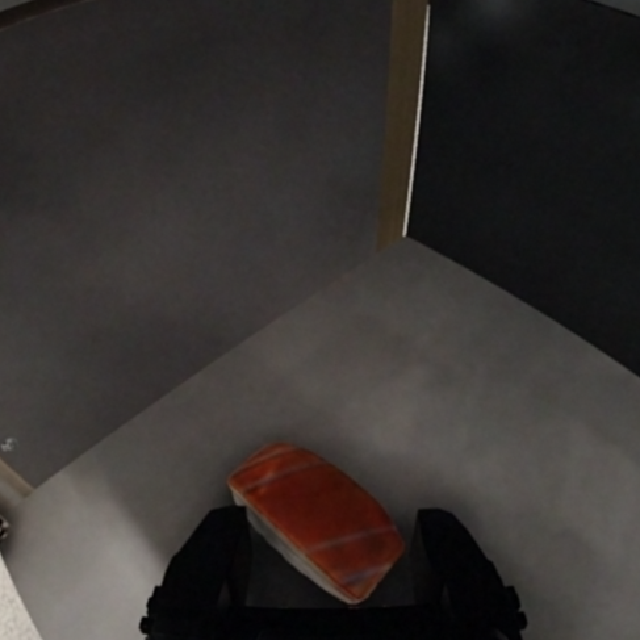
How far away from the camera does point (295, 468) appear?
0.441 ft

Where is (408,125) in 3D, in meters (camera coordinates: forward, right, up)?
(0.213, 0.045, 0.101)

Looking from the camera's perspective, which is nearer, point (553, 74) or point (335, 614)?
point (335, 614)

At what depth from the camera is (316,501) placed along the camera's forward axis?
124 mm

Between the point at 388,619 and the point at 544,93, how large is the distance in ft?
0.66

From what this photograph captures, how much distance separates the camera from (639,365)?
18.6cm

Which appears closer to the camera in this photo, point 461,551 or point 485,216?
point 461,551

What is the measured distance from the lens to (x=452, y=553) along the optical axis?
0.339 feet

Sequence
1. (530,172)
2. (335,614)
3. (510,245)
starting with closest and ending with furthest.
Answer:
(335,614)
(530,172)
(510,245)

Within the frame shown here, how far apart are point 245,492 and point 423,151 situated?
19.0 cm

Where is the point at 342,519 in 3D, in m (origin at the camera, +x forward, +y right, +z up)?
(0.121, 0.006, -0.058)

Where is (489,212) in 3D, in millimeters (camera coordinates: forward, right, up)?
(216, 87, 57)

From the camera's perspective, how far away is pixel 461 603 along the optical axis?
0.282 feet

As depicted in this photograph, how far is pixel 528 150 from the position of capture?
0.18 metres

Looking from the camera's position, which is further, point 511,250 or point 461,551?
point 511,250

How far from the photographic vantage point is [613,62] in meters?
0.13

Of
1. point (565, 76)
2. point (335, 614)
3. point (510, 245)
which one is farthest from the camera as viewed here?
point (510, 245)

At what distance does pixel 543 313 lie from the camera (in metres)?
0.22

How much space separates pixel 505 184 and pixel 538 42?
0.07m

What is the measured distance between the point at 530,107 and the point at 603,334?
11.7cm

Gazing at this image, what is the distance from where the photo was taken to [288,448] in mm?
143

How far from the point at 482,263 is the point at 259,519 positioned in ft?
0.59
